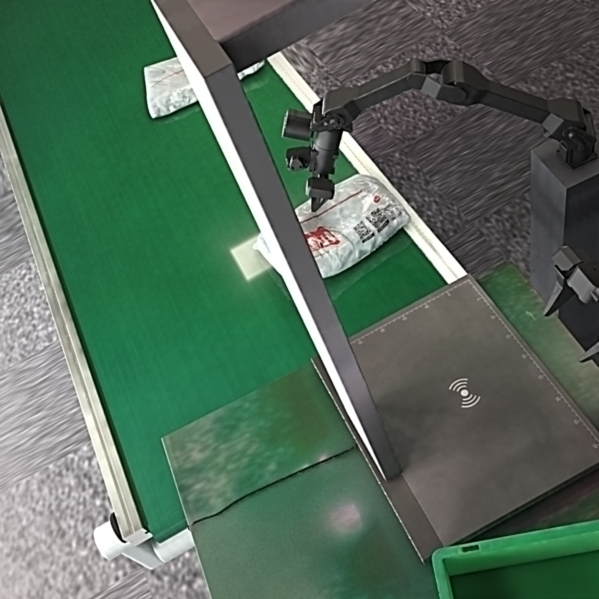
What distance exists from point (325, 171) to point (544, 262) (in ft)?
2.152

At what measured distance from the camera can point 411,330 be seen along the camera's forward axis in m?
1.387

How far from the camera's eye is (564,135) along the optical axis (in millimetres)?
1466

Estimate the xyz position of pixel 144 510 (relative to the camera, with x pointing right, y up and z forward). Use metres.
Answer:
(-0.317, -0.432, 1.462)

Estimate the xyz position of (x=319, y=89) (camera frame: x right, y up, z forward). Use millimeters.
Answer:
(90, 932, 3170)

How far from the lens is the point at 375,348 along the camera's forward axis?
1.385 m

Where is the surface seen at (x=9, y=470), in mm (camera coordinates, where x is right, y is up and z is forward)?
(-1015, -596, 2492)

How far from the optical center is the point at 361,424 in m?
1.041

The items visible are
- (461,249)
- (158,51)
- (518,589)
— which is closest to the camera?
(518,589)

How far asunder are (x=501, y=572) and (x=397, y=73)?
0.939 m

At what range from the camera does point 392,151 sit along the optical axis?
2.841 metres

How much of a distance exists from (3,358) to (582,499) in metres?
2.293

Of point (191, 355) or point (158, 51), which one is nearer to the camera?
point (191, 355)

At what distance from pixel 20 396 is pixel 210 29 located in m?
2.382

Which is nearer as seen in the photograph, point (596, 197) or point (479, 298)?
point (479, 298)

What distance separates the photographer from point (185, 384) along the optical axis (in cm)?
160.3

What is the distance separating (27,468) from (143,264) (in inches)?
42.48

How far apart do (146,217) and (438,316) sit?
2.966 feet

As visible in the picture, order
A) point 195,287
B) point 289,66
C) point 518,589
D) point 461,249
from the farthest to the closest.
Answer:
point 461,249
point 289,66
point 195,287
point 518,589

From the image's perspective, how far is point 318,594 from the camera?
1.195 m

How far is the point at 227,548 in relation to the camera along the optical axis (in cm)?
127.8

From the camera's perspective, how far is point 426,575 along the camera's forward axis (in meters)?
1.168
